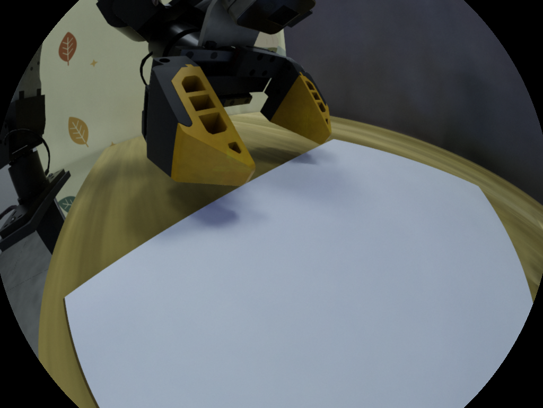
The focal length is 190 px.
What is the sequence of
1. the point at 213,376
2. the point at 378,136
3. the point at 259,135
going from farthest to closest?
1. the point at 378,136
2. the point at 259,135
3. the point at 213,376

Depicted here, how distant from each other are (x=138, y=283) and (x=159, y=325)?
0.023 metres

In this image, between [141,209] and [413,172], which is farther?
[413,172]

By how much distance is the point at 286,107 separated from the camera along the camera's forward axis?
166mm

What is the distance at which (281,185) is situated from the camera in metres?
0.129

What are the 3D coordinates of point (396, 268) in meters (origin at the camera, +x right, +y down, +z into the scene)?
(0.053, 0.027, 0.067)

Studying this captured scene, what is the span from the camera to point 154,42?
120 mm

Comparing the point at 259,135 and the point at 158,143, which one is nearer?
the point at 158,143

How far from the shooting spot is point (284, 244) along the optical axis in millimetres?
83

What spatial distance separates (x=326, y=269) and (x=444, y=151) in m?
0.424

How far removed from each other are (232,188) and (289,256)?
0.073 metres

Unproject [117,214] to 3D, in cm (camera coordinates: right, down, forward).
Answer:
(-10.8, 0.7, 10.6)

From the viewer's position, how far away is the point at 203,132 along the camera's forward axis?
72mm

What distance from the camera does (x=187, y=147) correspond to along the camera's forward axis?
7.2cm

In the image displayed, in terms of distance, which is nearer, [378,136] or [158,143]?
[158,143]

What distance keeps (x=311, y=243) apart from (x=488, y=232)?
0.461ft

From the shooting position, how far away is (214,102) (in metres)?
0.078

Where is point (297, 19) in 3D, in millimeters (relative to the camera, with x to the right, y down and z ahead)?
(18, -131, 93)

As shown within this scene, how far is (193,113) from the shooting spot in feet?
0.229

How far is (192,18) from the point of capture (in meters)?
0.130

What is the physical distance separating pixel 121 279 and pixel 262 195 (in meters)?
0.090

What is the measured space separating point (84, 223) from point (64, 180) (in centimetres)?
26.4

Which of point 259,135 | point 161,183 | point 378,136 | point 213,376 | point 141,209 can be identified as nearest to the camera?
point 213,376
